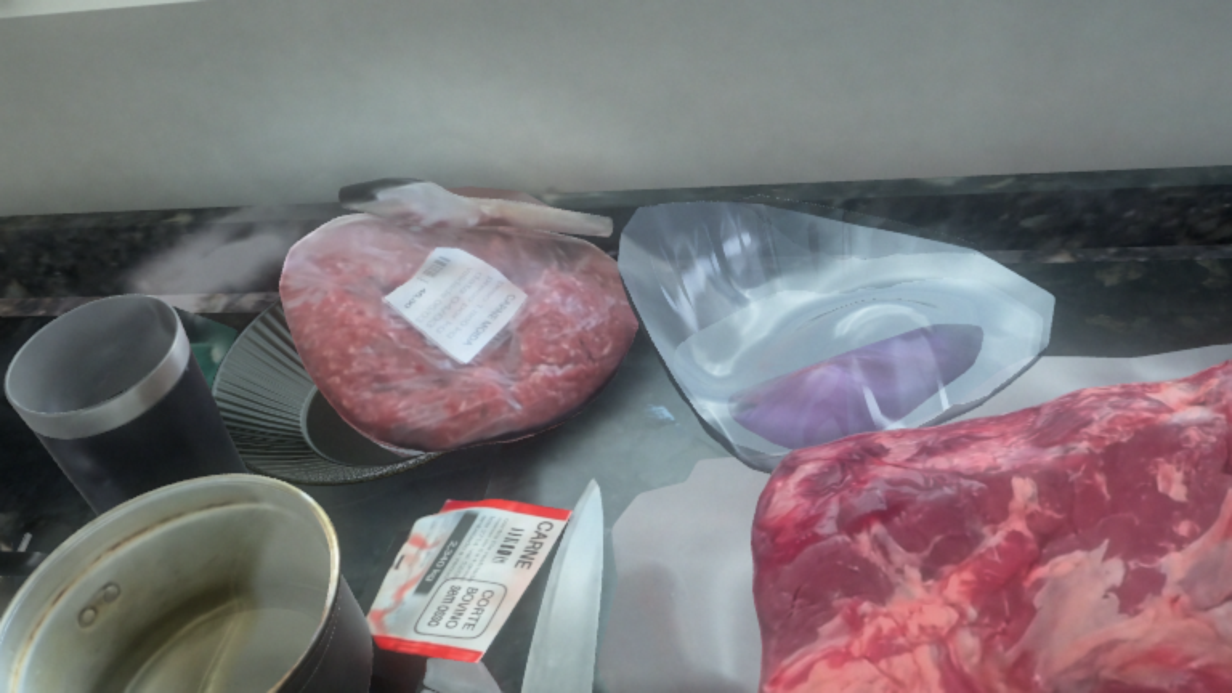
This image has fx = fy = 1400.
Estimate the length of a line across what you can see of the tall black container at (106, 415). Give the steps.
True span ~ 9.0 cm
Opposite edges: (43, 444), (202, 373)
Span in pixels = sqrt((202 - 43)**2 + (444 - 373)**2) = 174 px
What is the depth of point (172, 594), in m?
0.773
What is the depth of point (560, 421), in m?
0.847
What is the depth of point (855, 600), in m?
0.647
